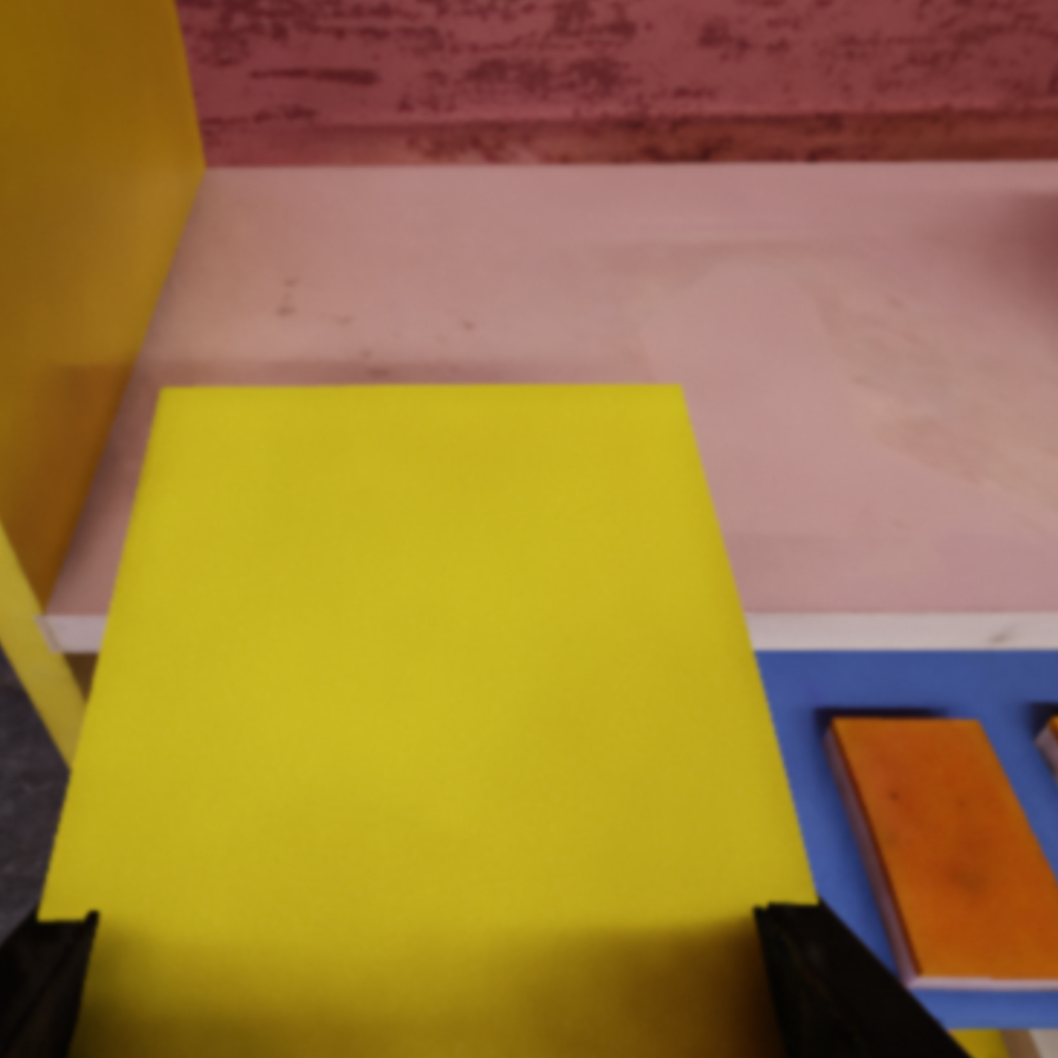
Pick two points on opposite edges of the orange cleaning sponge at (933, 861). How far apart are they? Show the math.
True size ~ 7.4 cm
Edges: (870, 883), (1031, 829)
Apparent size = sqrt((1031 - 870)**2 + (883 - 829)**2) = 170 px
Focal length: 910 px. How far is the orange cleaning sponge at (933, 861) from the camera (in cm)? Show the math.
Depth = focal length * true size / apparent size = 910 * 7.4 / 170 = 39.6 cm
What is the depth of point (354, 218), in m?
0.289
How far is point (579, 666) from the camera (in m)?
0.096
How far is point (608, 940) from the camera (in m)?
0.080
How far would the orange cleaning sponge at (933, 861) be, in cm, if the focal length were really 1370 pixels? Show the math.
Depth = focal length * true size / apparent size = 1370 * 7.4 / 170 = 59.6 cm
